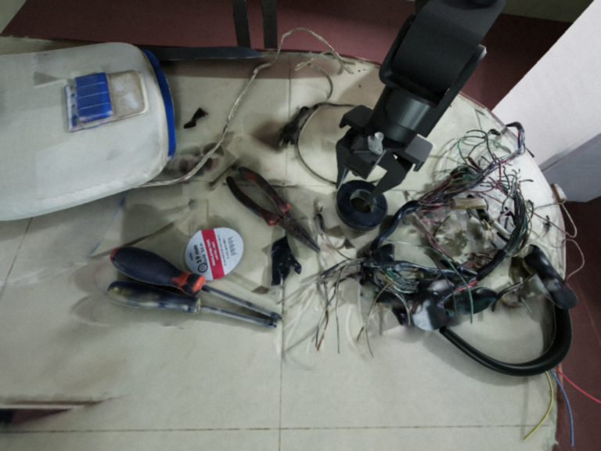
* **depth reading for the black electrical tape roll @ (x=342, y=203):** 373 mm
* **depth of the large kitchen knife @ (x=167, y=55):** 465 mm
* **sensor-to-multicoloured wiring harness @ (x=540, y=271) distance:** 351 mm
